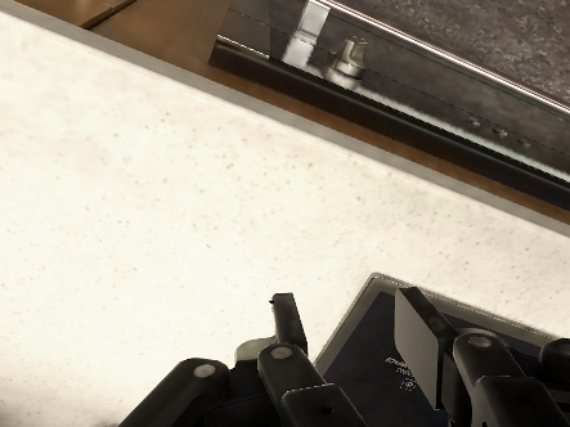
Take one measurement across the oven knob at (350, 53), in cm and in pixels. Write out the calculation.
Actual size ≈ 3.5 cm
Endpoints: (341, 73), (358, 38)
Apparent size = √((358 - 341)² + (73 - 38)²) = 39 px
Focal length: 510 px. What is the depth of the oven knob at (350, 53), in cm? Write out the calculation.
Distance = focal length · actual size / apparent size = 510 · 3.5 / 39 = 45.8 cm
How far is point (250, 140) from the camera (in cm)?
28.7
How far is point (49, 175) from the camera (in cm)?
30.0
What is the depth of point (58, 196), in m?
0.31
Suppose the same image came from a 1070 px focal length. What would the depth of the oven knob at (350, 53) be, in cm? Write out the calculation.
Distance = focal length · actual size / apparent size = 1070 · 3.5 / 39 = 96.0 cm
